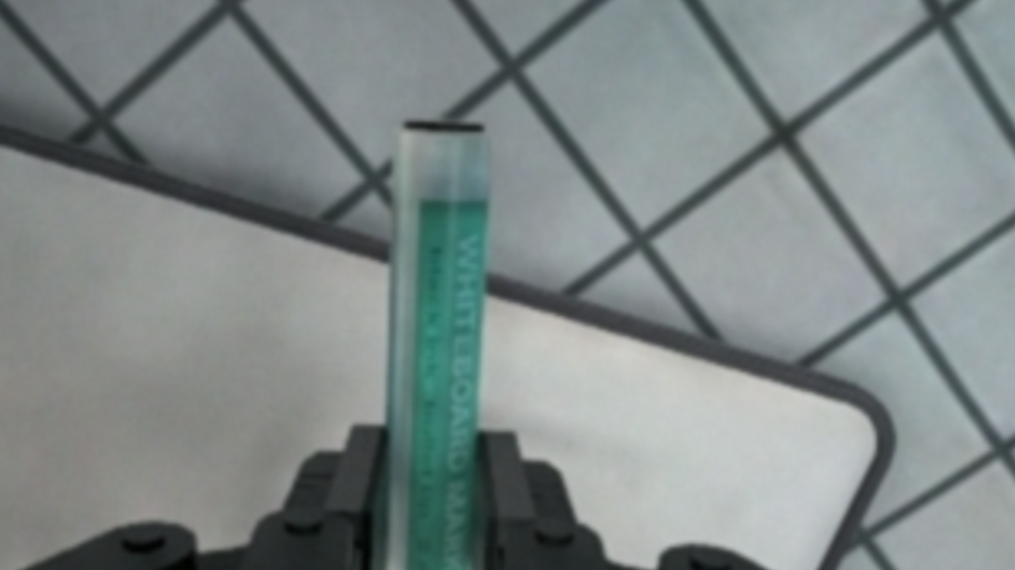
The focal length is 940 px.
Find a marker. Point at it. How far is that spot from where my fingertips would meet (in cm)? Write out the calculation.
Where the fingertips would meet: at (430, 497), depth ≈ 15.6 cm
Marker: at (423, 228), depth ≈ 13.9 cm
Ahead = object depth − fingertip depth = 13.9 − 15.6 = -1.7 cm
Right of the fingertips ≈ -0.1 cm
Down from the fingertips ≈ -4.2 cm
Straight-line distance = √(ahead² + right² + down²) = √((-1.7)² + (-0.1)² + (-4.2)²) = 4.5 cm
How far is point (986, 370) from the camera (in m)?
0.22
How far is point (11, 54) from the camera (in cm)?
20.0
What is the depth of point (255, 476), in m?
0.22
